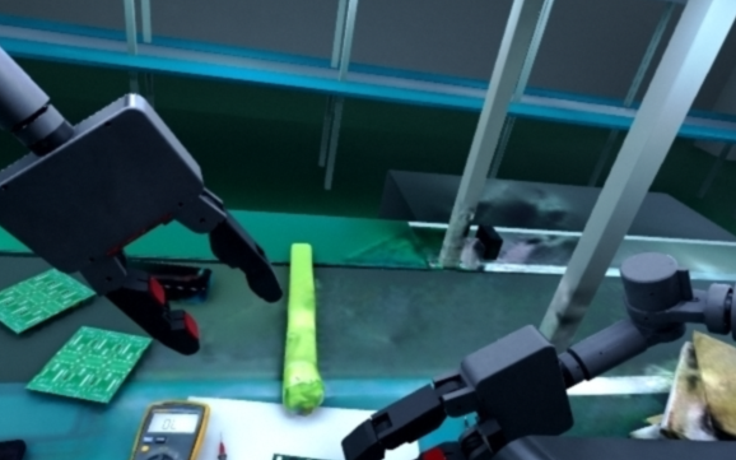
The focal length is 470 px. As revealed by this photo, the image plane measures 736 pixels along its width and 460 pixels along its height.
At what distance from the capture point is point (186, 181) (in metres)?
0.49

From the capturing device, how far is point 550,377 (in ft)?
2.00

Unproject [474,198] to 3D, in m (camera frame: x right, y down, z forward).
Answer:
(0.254, -0.075, 1.130)

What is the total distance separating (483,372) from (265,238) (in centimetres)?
76.0

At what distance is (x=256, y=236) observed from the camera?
3.974 ft

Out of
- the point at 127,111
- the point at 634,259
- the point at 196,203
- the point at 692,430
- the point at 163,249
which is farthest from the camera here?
the point at 163,249

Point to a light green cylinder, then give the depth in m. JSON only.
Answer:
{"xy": [303, 354], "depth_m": 0.830}

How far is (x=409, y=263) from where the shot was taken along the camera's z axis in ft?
4.02

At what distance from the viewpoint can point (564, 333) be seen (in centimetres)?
82.7

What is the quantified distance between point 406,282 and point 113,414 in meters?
0.67

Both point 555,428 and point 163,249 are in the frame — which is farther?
point 163,249

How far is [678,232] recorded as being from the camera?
6.145 ft

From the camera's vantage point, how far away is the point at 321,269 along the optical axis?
113.7cm

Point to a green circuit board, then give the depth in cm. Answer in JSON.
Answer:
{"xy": [89, 375], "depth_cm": 74.6}

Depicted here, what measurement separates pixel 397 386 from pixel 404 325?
0.17 m

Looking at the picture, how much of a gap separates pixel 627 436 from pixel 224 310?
0.79 metres

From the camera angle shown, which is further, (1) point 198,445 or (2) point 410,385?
(2) point 410,385

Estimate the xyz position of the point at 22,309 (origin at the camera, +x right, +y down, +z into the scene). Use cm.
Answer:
(-62.8, 14.4, 84.4)

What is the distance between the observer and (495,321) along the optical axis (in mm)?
1077
